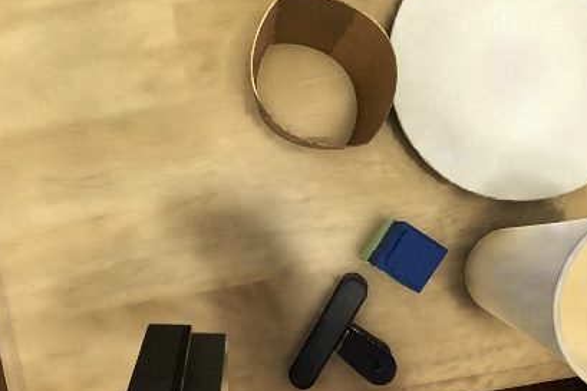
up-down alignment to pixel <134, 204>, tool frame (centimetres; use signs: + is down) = 4.8
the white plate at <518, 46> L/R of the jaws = right
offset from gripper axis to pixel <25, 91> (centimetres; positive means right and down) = (-13.7, -2.4)
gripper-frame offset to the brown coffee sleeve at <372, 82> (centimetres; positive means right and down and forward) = (8.8, -3.2, 22.6)
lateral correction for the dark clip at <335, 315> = right
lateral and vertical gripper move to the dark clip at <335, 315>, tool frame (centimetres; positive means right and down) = (7.1, 11.2)
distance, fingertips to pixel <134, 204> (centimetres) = 24.7
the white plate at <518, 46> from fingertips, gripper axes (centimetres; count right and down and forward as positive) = (19.0, -5.2, 25.9)
